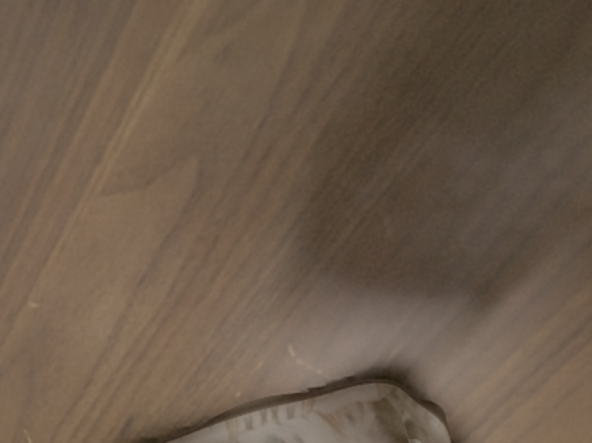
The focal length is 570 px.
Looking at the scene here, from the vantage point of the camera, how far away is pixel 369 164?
6.99 inches

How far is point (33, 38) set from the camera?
7.54 inches

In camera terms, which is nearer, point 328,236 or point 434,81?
point 434,81

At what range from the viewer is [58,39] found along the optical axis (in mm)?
189

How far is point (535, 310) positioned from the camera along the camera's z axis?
0.179m

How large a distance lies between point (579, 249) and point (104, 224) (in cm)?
15.8

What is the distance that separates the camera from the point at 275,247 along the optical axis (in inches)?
7.60

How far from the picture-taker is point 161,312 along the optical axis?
0.695 feet

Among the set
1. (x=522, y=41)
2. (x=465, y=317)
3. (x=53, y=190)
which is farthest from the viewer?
(x=53, y=190)

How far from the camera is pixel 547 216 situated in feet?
0.555

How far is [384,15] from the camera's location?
164mm

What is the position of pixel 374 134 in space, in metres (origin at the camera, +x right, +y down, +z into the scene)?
(0.024, -0.026, 0.174)

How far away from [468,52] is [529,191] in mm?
44

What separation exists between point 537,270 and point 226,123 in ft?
0.352

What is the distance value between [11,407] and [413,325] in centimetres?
17.5

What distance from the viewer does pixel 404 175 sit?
0.176 meters

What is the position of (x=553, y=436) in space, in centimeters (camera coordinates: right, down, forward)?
(8.7, 7.3, 19.0)

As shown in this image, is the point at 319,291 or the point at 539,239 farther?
the point at 319,291

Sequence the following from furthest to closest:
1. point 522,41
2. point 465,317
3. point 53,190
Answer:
point 53,190, point 465,317, point 522,41

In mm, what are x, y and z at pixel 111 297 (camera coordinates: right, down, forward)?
(-69, 28, 215)

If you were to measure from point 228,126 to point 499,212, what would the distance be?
3.48 inches

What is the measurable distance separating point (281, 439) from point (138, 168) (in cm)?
10.6

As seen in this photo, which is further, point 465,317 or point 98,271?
point 98,271
